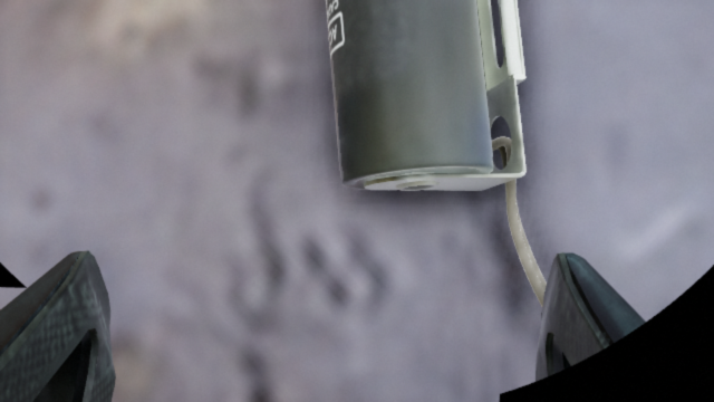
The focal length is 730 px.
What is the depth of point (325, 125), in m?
0.186
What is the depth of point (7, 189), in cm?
18.9
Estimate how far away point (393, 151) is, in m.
0.149
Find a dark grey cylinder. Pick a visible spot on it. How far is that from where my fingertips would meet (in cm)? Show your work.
Where the fingertips would meet: at (320, 285), depth: about 11.7 cm
Dark grey cylinder: at (443, 106), depth: about 15.0 cm
Ahead = object depth - fingertip depth = 15.0 - 11.7 = 3.3 cm
Right of the fingertips: about 2.4 cm
Down from the fingertips: about -3.3 cm
Distance = sqrt(ahead^2 + right^2 + down^2) = sqrt(3.3^2 + 2.4^2 + (-3.3)^2) = 5.2 cm
